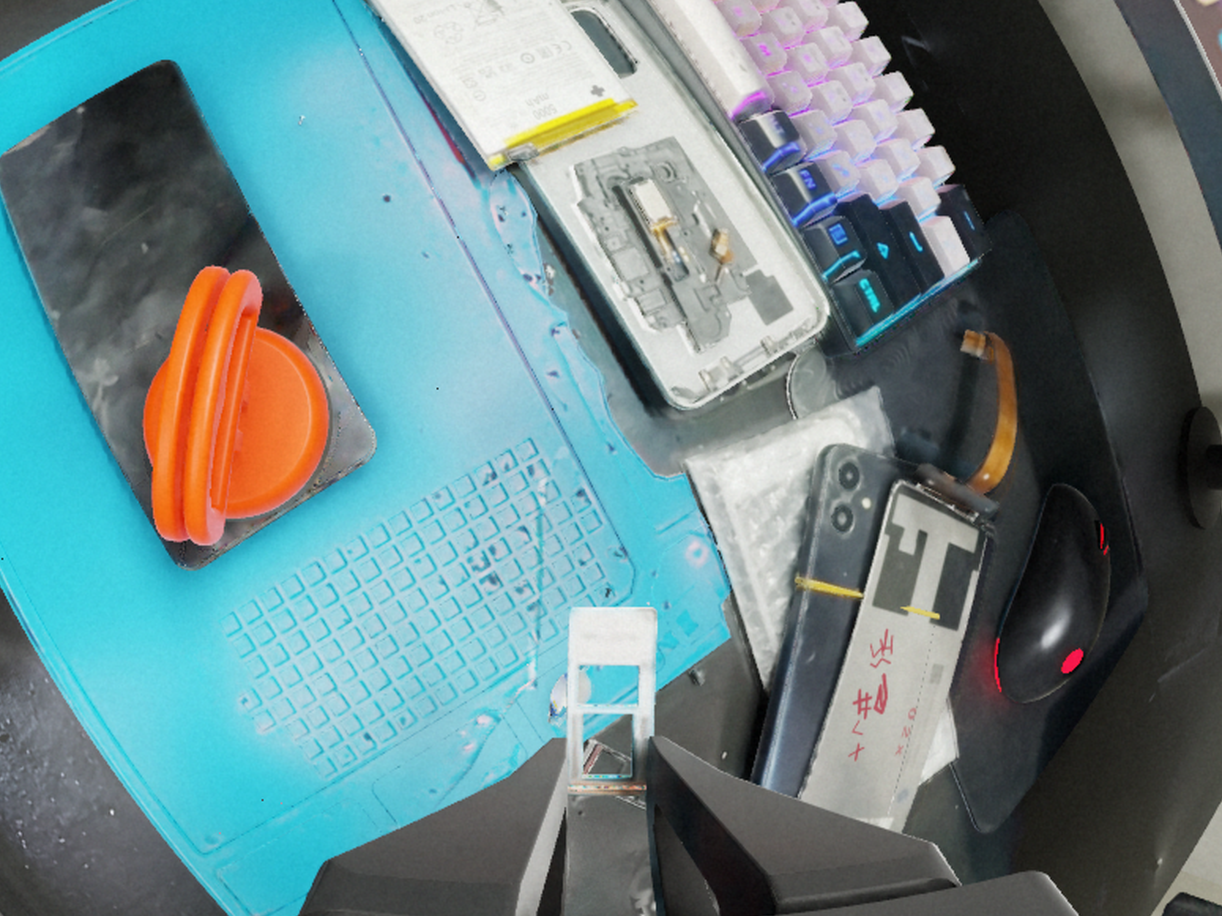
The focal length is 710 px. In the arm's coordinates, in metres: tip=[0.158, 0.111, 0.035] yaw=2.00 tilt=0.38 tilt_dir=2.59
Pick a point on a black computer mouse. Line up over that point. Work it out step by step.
Black computer mouse: pixel (1063, 629)
Spot straight below the gripper: (492, 647)
Error right in the image ~ 0.272 m
Error up in the image ~ -0.014 m (measured in the arm's xy plane; from this camera angle, the point appears above the landing spot)
Image right, in the arm's axes = (cos(yaw), sin(yaw)) = (cos(2.00), sin(2.00)) = (-0.416, 0.909)
Image up, in the arm's axes = (-sin(yaw), cos(yaw)) = (-0.909, -0.416)
Move = error right * image right + error up * image up = 0.272 * (-0.416, 0.909) + (-0.014) * (-0.909, -0.416) = (-0.100, 0.253) m
New position = tip + move = (0.158, 0.111) + (-0.100, 0.253) = (0.058, 0.364) m
Distance to move = sqrt((-0.100)**2 + 0.253**2) = 0.272 m
Lined up to begin with (within 0.02 m)? 0.272 >= 0.02, so no
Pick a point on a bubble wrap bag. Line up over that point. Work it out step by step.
Bubble wrap bag: pixel (740, 506)
Spot straight below the gripper: (492, 647)
Error right in the image ~ 0.091 m
Error up in the image ~ 0.047 m
Image right, in the arm's axes = (cos(yaw), sin(yaw)) = (cos(2.00), sin(2.00)) = (-0.416, 0.909)
Image up, in the arm's axes = (-sin(yaw), cos(yaw)) = (-0.909, -0.416)
Move = error right * image right + error up * image up = 0.091 * (-0.416, 0.909) + 0.047 * (-0.909, -0.416) = (-0.081, 0.063) m
New position = tip + move = (0.158, 0.111) + (-0.081, 0.063) = (0.077, 0.174) m
Distance to move = sqrt((-0.081)**2 + 0.063**2) = 0.103 m
Lined up to begin with (within 0.02 m)? 0.103 >= 0.02, so no
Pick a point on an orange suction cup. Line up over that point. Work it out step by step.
Orange suction cup: pixel (227, 461)
Spot straight below the gripper: (492, 647)
Error right in the image ~ -0.077 m
Error up in the image ~ 0.060 m
Image right, in the arm's axes = (cos(yaw), sin(yaw)) = (cos(2.00), sin(2.00)) = (-0.416, 0.909)
Image up, in the arm's axes = (-sin(yaw), cos(yaw)) = (-0.909, -0.416)
Move = error right * image right + error up * image up = -0.077 * (-0.416, 0.909) + 0.060 * (-0.909, -0.416) = (-0.023, -0.095) m
New position = tip + move = (0.158, 0.111) + (-0.023, -0.095) = (0.135, 0.016) m
Distance to move = sqrt((-0.023)**2 + (-0.095)**2) = 0.098 m
Lined up to begin with (within 0.02 m)? 0.098 >= 0.02, so no
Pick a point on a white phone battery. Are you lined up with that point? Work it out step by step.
White phone battery: pixel (536, 79)
Spot straight below the gripper: (492, 647)
Error right in the image ~ 0.010 m
Error up in the image ~ 0.199 m
Image right, in the arm's axes = (cos(yaw), sin(yaw)) = (cos(2.00), sin(2.00)) = (-0.416, 0.909)
Image up, in the arm's axes = (-sin(yaw), cos(yaw)) = (-0.909, -0.416)
Move = error right * image right + error up * image up = 0.010 * (-0.416, 0.909) + 0.199 * (-0.909, -0.416) = (-0.185, -0.074) m
New position = tip + move = (0.158, 0.111) + (-0.185, -0.074) = (-0.027, 0.037) m
Distance to move = sqrt((-0.185)**2 + (-0.074)**2) = 0.199 m
Lined up (within 0.02 m)? 0.199 >= 0.02, so no
